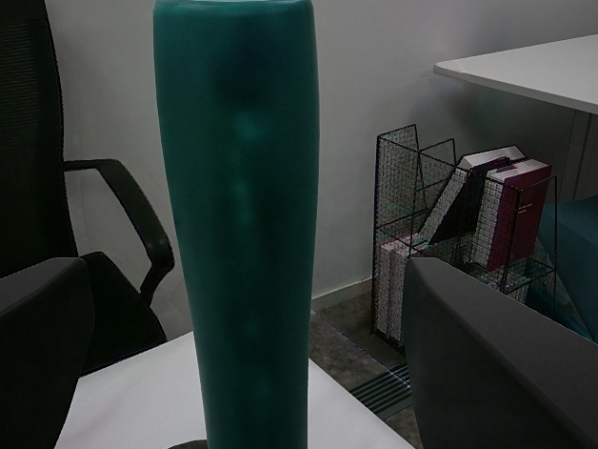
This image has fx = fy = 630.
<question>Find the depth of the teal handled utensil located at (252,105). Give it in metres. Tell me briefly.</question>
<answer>The teal handled utensil located at (252,105) sits about 0.083 m away.</answer>
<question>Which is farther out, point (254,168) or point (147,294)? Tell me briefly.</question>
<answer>My answer is point (147,294).</answer>
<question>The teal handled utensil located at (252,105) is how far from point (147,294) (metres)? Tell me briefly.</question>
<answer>approx 1.127 m</answer>
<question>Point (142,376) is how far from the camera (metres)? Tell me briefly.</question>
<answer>About 0.601 m.</answer>
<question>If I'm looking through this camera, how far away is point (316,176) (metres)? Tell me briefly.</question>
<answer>Looks like 0.096 m.</answer>
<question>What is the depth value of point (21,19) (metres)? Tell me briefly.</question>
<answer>About 1.084 m from the camera.</answer>
